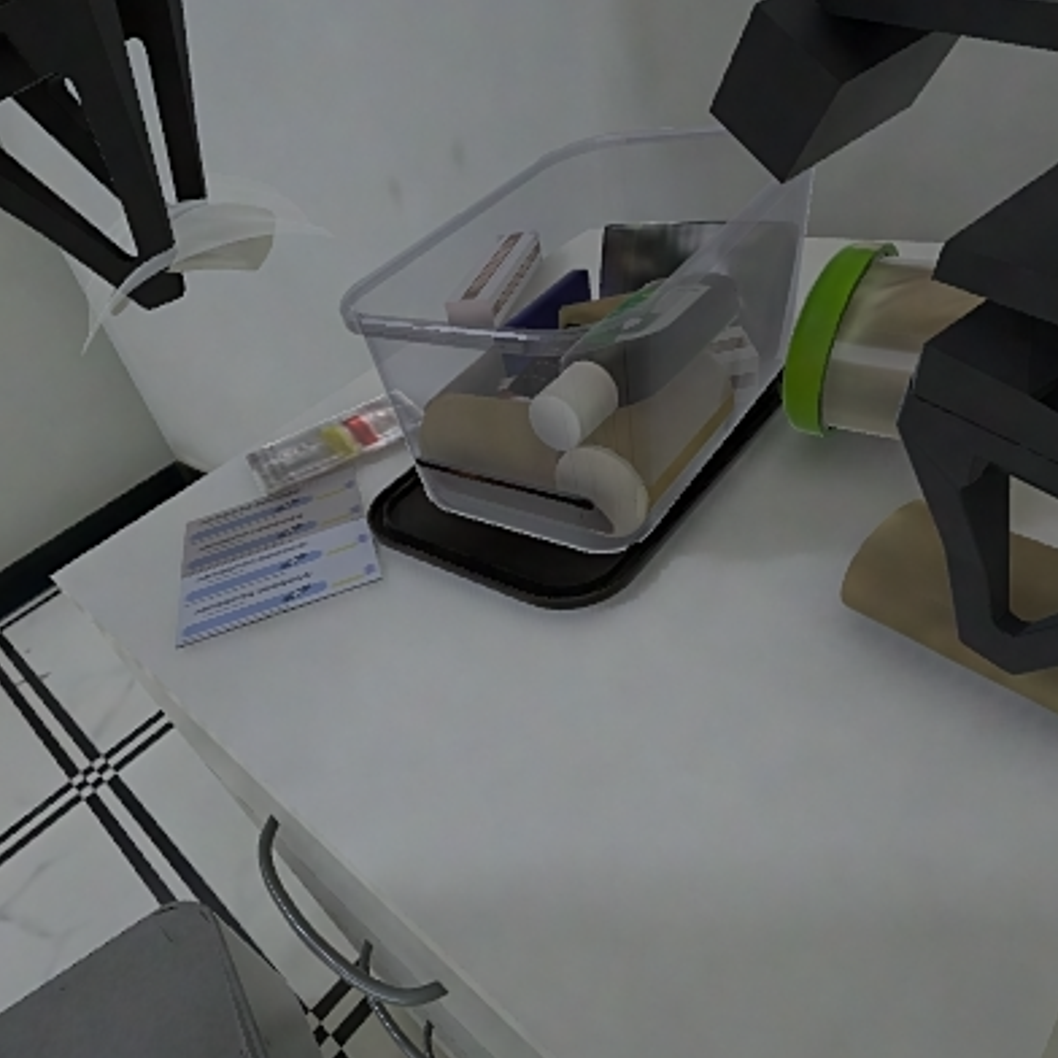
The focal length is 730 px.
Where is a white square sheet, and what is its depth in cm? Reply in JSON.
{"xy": [228, 222], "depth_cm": 22.3}
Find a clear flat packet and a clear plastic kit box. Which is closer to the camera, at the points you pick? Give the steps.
Clear flat packet: at (368, 433), depth ≈ 38.3 cm
Clear plastic kit box: at (573, 411), depth ≈ 22.8 cm
Depths: 22.8 < 38.3
Closer to the camera: clear plastic kit box
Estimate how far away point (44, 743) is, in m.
1.239
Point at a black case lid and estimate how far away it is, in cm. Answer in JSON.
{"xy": [435, 530], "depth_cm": 31.2}
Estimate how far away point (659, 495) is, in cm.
26.5
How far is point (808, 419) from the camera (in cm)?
27.8
